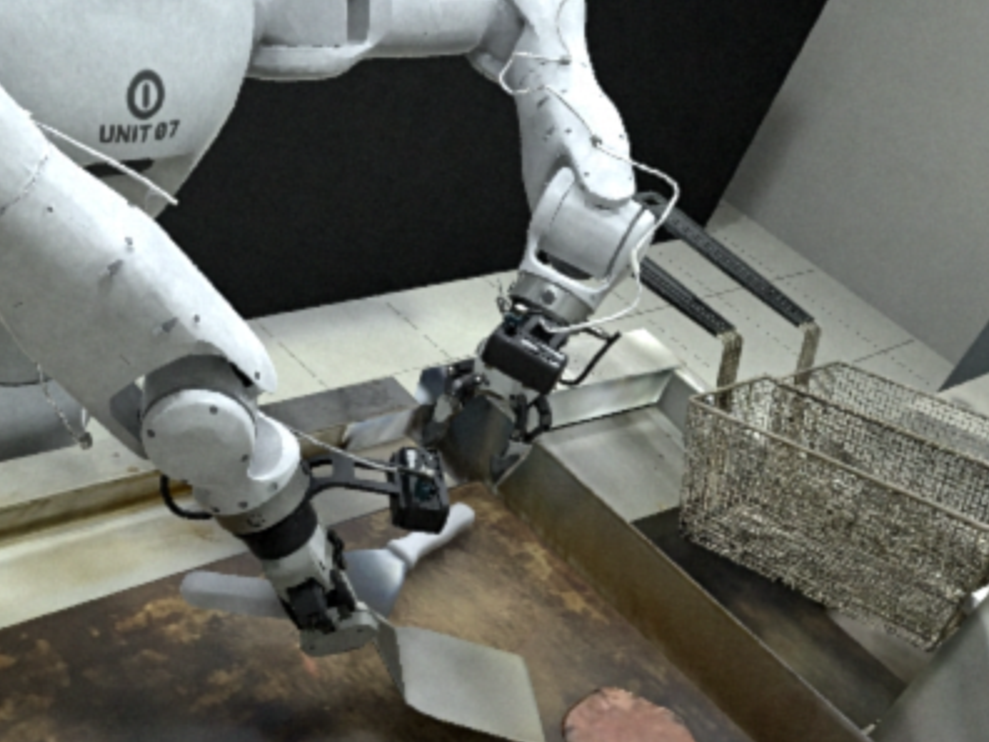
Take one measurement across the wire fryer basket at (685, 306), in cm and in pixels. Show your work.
Actual span ≈ 20.3 cm
Edges: (746, 566), (839, 402)
Span in pixels = √((839 − 746)² + (566 − 402)²) = 189 px
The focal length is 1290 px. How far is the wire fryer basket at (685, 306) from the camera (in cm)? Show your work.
Distance = focal length × actual span ÷ span in pixels = 1290 × 20.3 ÷ 189 = 138.6 cm
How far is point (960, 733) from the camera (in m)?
1.16
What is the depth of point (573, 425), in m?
1.66
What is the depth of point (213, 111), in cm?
106.4
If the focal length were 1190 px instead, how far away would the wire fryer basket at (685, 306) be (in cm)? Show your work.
Distance = focal length × actual span ÷ span in pixels = 1190 × 20.3 ÷ 189 = 127.8 cm
